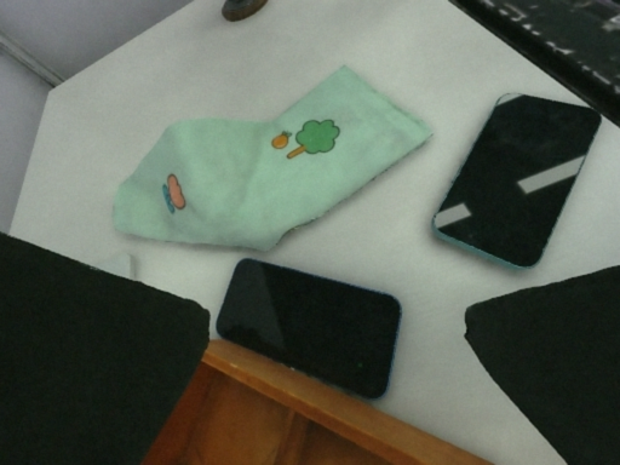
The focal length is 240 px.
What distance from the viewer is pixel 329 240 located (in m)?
0.22

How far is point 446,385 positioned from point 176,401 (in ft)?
0.55

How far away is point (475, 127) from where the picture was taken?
0.722 feet

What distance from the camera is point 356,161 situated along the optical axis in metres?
0.23

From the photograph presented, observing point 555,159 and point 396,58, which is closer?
point 555,159

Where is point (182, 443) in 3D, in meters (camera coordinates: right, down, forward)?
(-0.095, 0.157, 0.181)

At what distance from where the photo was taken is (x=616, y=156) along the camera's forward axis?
7.06 inches

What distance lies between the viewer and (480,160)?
0.20 m

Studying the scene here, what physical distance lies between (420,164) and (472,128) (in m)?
0.06

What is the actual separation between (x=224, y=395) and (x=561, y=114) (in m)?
0.35

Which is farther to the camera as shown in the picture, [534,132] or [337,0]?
[337,0]

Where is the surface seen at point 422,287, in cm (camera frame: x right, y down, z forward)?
(8.5, 4.2, 18.5)

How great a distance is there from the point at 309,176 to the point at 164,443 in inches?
9.22

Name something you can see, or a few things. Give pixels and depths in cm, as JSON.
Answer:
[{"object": "black phone", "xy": [522, 172], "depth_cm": 18.4}, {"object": "green cloth", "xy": [248, 177], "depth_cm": 25.6}]

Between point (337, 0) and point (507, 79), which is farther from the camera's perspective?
point (337, 0)

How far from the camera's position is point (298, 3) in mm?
383

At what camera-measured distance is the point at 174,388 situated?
62mm

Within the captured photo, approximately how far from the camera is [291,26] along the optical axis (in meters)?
0.36
